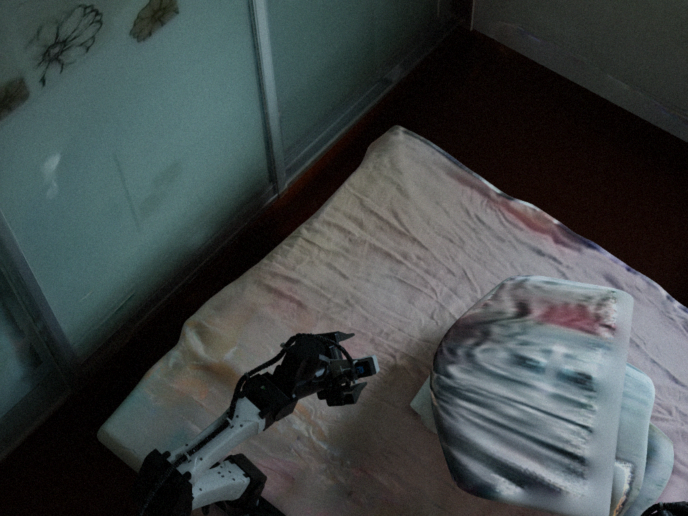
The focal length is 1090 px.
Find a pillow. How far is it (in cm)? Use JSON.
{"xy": [564, 363], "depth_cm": 216.6}
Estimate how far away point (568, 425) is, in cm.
209.8
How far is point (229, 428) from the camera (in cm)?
185.8
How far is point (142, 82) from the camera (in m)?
2.295
